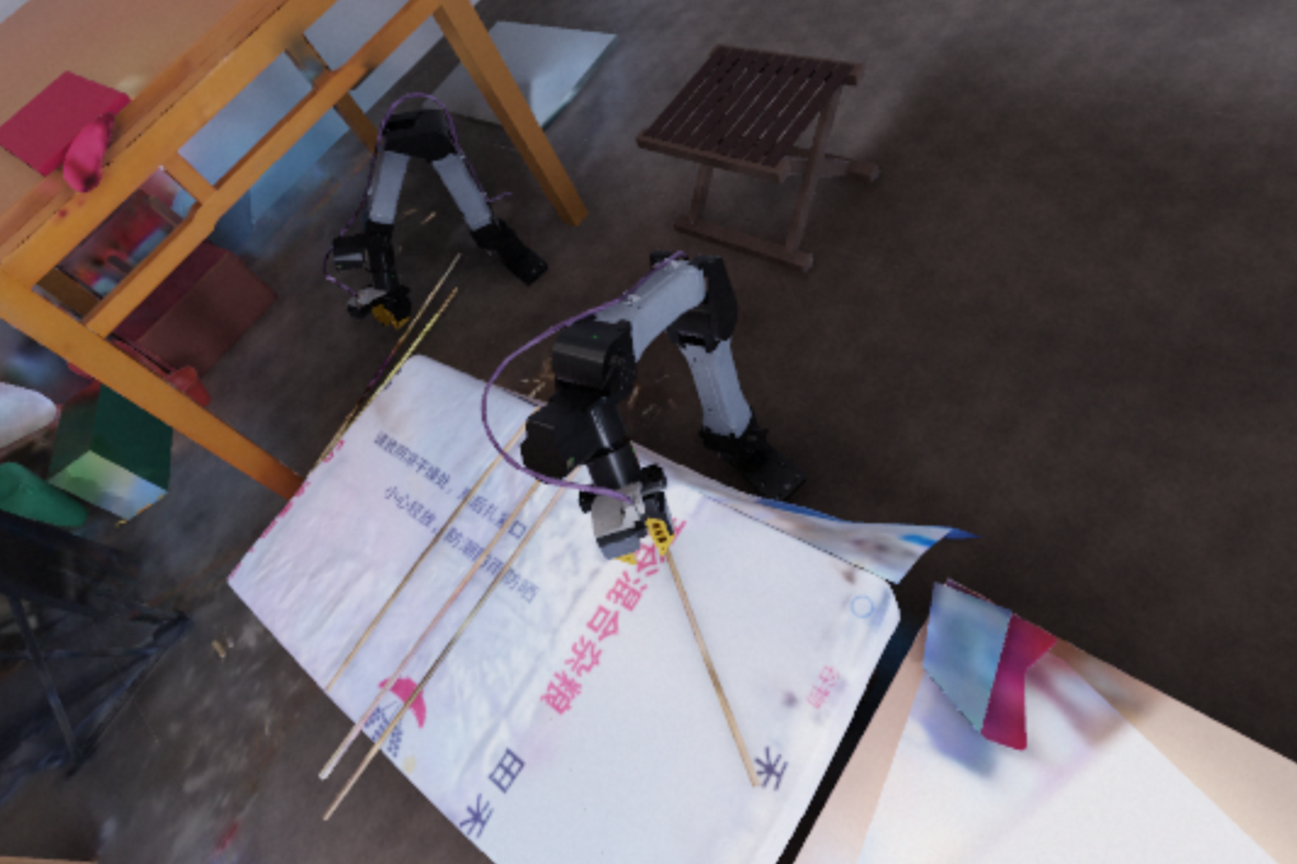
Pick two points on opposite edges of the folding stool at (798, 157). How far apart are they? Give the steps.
Actual span ≈ 45.2 cm
Edge pixels: (662, 112), (873, 182)
Span in the image = √((873 - 662)² + (182 - 112)²) = 222 px
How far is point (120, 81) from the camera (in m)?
1.14
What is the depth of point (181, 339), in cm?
195.9
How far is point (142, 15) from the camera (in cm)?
128.4
